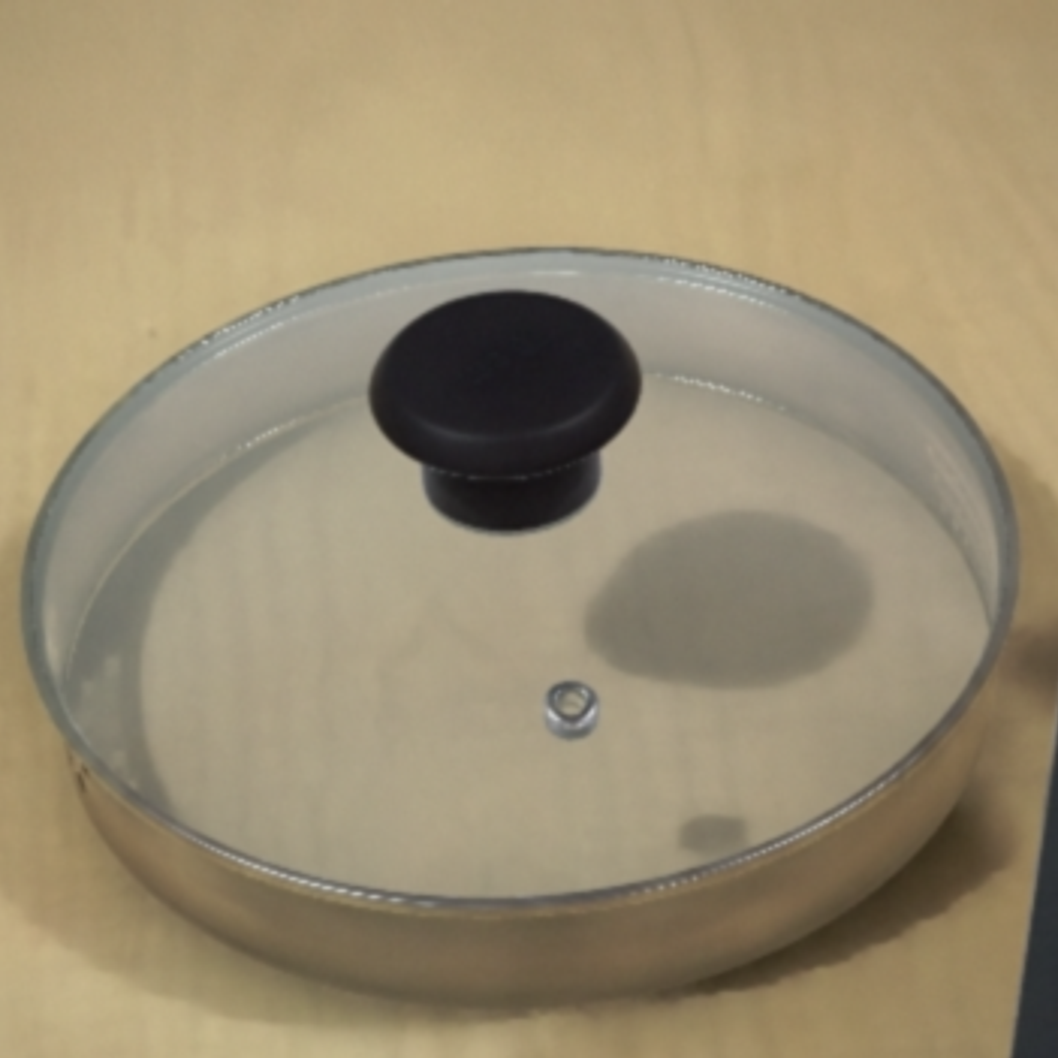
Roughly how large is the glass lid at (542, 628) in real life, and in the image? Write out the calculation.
Actual size: about 20.0 cm
Endpoints: (21, 628), (1009, 628)
Size in pixels = 1009 - 21 = 988 px
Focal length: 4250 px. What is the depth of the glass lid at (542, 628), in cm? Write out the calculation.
Depth = focal length * actual size / size in pixels = 4250 * 20.0 / 988 = 86.0 cm
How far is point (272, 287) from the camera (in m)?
1.00
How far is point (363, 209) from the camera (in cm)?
102.4
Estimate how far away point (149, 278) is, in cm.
100.8
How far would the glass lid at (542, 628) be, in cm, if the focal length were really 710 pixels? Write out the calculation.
Depth = focal length * actual size / size in pixels = 710 * 20.0 / 988 = 14.4 cm
